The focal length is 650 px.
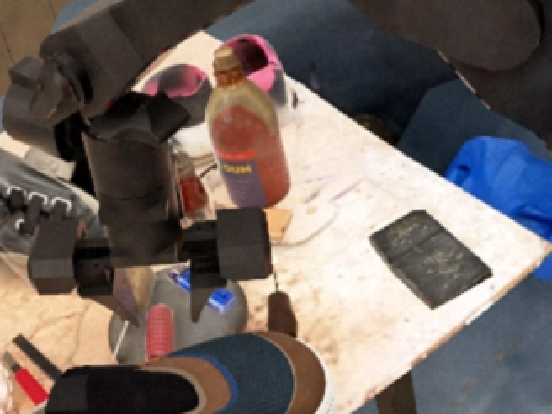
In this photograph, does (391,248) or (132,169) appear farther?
(391,248)

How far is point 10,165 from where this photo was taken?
0.684 m

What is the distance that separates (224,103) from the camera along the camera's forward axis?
2.015ft

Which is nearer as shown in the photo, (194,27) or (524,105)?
(524,105)

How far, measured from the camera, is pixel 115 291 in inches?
19.21

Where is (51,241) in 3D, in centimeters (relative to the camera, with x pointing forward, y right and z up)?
(47.9, -17.3, -2.9)

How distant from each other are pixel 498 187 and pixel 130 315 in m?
0.733

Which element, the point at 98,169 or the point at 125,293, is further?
the point at 125,293

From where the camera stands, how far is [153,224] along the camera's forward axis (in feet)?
1.463

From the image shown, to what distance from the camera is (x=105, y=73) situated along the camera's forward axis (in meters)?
0.344

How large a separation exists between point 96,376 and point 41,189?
0.295 meters

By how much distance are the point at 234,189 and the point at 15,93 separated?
0.930 ft

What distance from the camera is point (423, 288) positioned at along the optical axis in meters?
0.553

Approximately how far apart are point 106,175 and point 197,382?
15.6 cm

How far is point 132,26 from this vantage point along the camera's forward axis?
0.325 meters

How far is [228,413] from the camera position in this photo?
0.427m

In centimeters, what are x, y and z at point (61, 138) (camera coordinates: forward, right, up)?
(43.1, -14.9, 4.3)

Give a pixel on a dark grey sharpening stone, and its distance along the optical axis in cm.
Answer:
(436, 273), 56.2 cm
